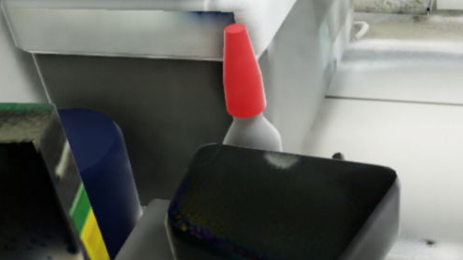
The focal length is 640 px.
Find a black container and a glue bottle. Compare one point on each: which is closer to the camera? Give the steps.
Black container: at (297, 221), depth ≈ 21.4 cm
Glue bottle: at (248, 94), depth ≈ 24.6 cm
Comparison: 21.4 < 24.6
Answer: black container
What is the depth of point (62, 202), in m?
0.180
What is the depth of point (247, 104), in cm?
24.8
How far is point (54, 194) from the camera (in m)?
0.176
